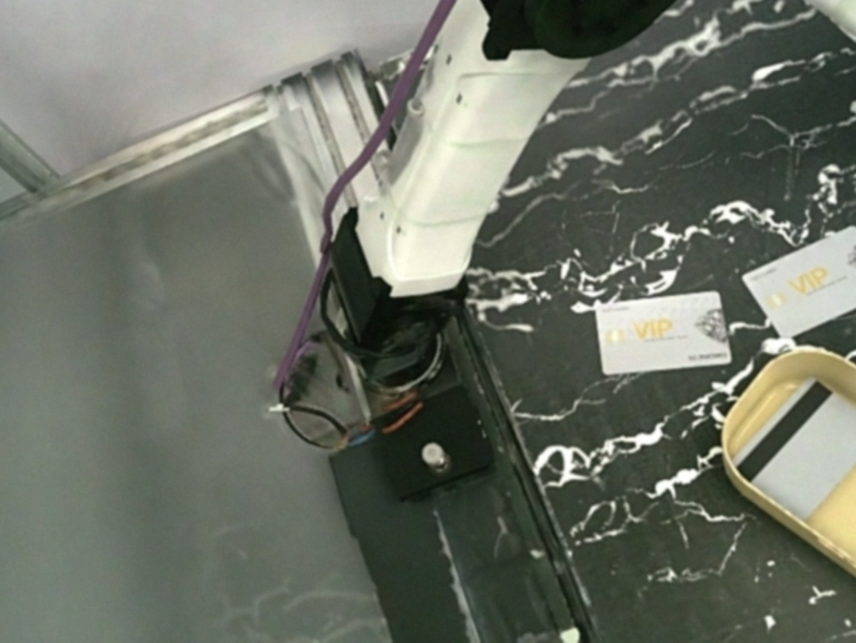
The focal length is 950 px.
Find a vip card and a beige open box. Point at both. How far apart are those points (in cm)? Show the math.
Vip card: at (816, 275), depth ≈ 66.2 cm
Beige open box: at (844, 515), depth ≈ 59.0 cm
Difference across the image ≈ 14.8 cm
Depth difference = 66.2 - 59.0 = 7.2 cm
Distance = √(difference across the image² + depth difference²) = √(14.8² + 7.2²) = 16.5 cm
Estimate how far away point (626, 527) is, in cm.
62.4
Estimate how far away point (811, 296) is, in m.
0.656
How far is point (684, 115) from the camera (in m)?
0.747
